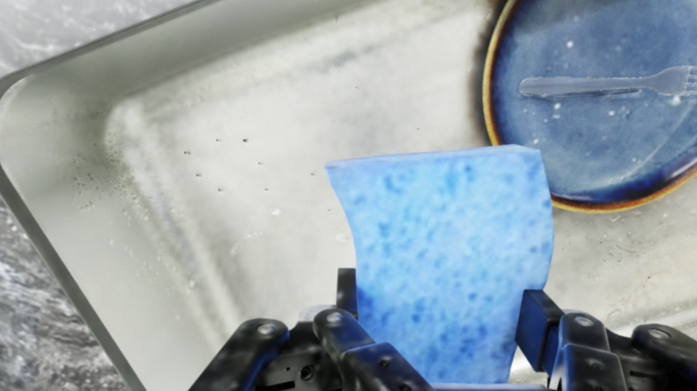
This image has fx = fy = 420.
The camera depth at the fork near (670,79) is 33.9 cm.
The left-right offset of the fork with respect to the end effector is 22.8 cm right.
